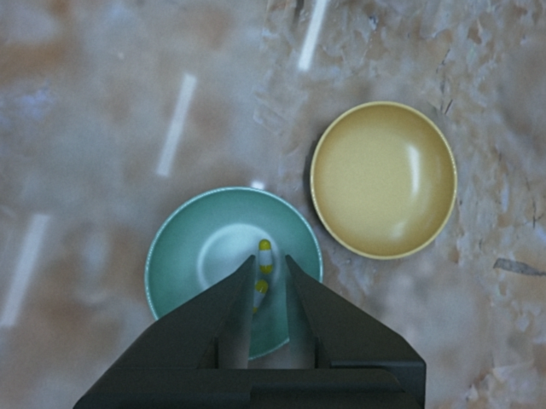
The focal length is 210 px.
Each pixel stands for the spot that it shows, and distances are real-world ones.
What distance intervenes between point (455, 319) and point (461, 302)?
1.4 cm

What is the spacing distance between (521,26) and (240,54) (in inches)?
8.87

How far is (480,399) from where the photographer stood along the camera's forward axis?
0.524 ft

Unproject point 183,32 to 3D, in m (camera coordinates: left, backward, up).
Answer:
(0.057, -0.134, 0.110)

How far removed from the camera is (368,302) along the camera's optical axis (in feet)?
0.488

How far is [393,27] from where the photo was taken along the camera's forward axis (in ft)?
0.500

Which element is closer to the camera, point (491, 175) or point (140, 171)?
point (140, 171)

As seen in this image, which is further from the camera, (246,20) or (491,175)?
(491,175)

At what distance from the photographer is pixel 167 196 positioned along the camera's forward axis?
132mm

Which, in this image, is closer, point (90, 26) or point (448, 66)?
point (90, 26)

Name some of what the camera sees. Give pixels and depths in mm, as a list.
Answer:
- yellow round dish [370, 155]: 146 mm

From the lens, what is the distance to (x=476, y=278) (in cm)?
16.0

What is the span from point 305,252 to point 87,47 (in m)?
0.183

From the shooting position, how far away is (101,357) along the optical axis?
12.7 cm

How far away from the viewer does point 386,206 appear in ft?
0.483

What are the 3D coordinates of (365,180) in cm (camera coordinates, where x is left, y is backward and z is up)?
(-6.4, -14.5, 1.7)

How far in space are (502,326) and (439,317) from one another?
0.055 metres

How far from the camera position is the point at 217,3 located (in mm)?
137
